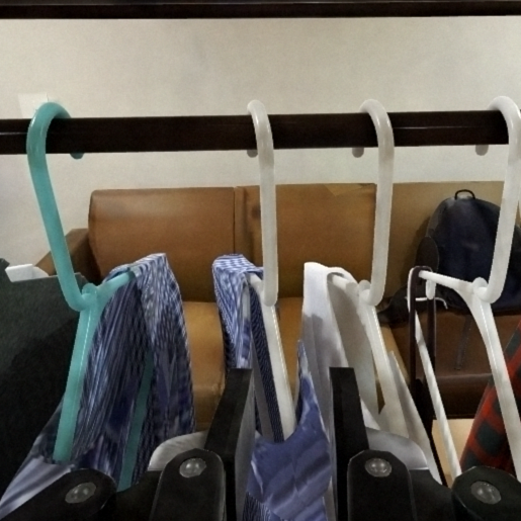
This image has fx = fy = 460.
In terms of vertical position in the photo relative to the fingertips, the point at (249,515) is further down.
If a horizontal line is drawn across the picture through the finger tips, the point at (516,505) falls below it.
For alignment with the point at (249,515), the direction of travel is left.
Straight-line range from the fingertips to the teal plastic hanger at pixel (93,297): 15.1 cm.
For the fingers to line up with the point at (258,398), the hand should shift 3.1 cm left.
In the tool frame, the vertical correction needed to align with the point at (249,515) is 19.9 cm down.
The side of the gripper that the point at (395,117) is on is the right.
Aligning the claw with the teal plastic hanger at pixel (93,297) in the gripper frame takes 10.7 cm left and 1.1 cm down.
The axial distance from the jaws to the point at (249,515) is 16.6 cm.
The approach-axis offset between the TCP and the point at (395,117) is 9.2 cm.
